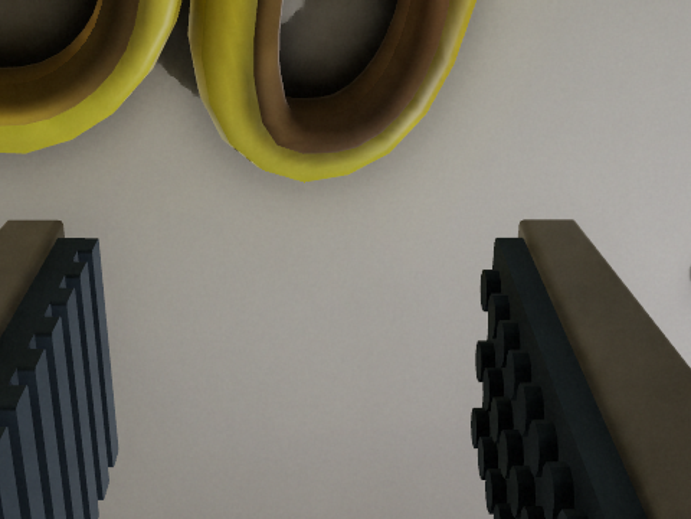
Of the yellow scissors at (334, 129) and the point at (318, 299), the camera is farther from the point at (318, 299).
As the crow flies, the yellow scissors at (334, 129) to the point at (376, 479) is 0.072 m.
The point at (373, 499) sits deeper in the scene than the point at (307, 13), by 0.051 m.
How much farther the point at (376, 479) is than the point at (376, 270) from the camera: 0.024 m.
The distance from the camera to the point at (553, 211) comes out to 0.153 m.
